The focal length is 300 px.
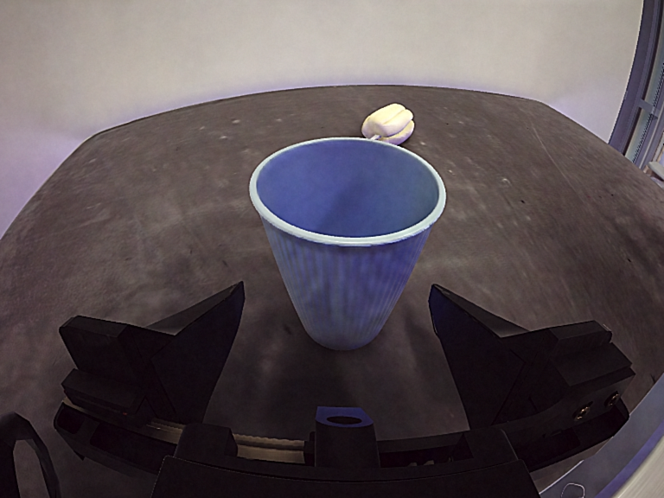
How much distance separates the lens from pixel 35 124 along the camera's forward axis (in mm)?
457

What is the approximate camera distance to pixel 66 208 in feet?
0.994

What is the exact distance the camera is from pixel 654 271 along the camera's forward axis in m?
0.211

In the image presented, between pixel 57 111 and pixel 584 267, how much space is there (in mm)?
1060

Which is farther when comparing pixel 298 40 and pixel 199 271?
pixel 298 40

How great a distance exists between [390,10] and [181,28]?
0.475m

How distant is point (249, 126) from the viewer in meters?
0.446

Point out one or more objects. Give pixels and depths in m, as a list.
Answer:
- blue cup (381, 193): 0.162 m
- cup brush (380, 129): 0.344 m

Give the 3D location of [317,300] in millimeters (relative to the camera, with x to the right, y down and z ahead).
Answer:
(-6, 23, 129)

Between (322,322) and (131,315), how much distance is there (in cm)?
15.9

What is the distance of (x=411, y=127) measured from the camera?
0.375m

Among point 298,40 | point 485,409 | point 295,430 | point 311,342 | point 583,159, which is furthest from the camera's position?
point 298,40

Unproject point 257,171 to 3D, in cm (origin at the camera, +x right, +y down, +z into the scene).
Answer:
(-3.3, -3.4, 12.5)

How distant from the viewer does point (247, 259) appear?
0.233 metres

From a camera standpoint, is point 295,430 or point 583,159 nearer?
point 295,430

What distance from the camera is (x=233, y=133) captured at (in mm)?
427

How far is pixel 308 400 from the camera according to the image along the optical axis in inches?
6.06

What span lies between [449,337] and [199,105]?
2.239 ft
